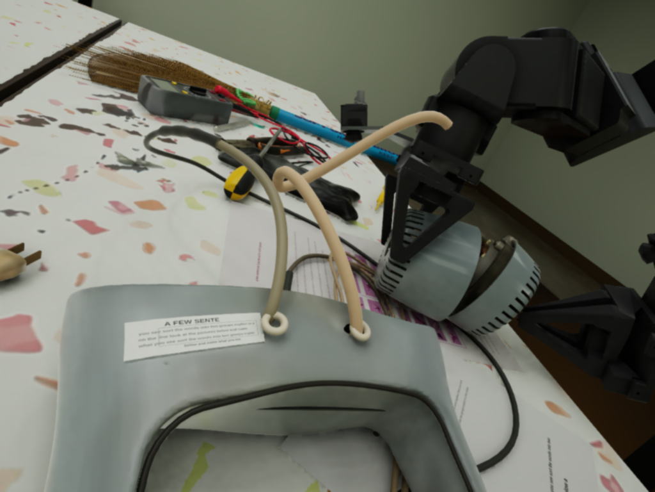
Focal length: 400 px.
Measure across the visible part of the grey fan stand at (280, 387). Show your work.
Real span: about 18.6 cm
Opposite edges: (57, 387), (448, 387)
Span in the image = 448 - 57 = 391 px
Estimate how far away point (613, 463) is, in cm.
33.5
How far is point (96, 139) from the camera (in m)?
0.460
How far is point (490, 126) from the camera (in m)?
0.369
